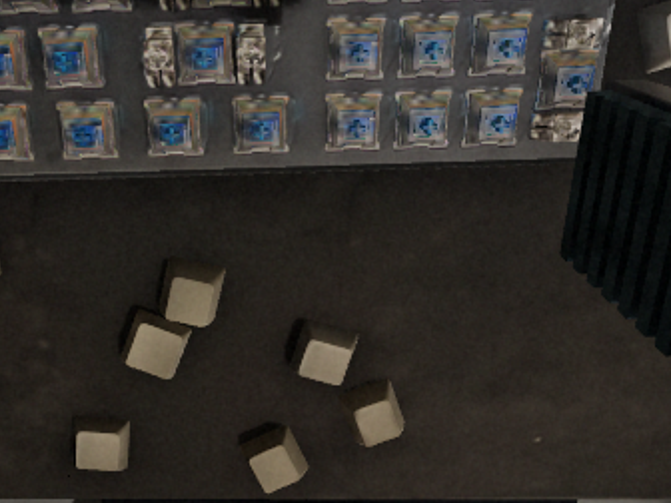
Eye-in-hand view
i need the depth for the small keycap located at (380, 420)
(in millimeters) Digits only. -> 248
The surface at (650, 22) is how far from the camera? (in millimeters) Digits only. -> 238
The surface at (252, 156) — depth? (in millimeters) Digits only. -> 219
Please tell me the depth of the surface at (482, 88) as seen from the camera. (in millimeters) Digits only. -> 220
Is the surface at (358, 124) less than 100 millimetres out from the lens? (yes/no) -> No
